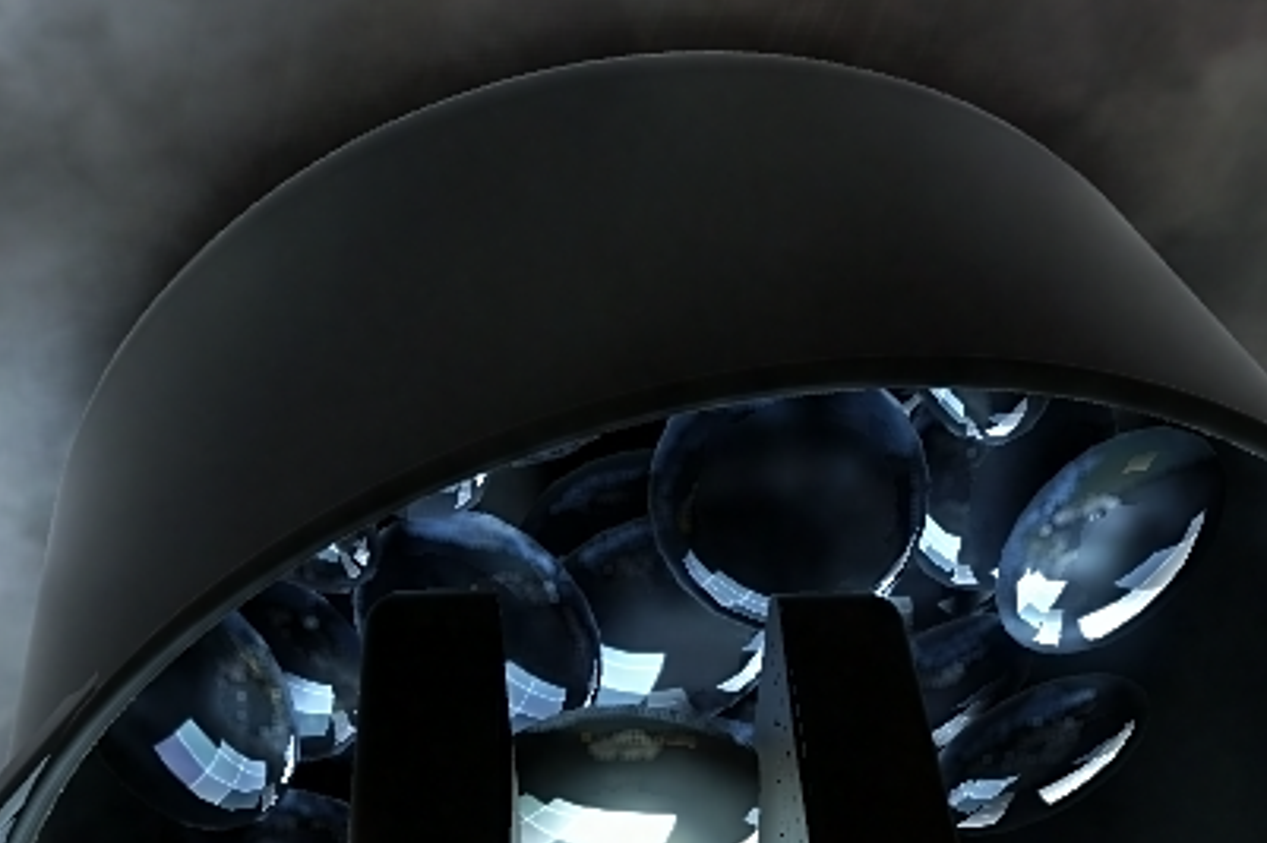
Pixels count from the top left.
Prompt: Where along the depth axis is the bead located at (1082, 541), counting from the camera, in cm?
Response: About 13.0 cm.

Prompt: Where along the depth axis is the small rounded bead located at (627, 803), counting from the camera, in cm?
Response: About 11.1 cm.

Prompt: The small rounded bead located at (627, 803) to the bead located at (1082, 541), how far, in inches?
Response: About 1.5 in.

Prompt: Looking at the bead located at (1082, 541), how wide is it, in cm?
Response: About 1.7 cm.

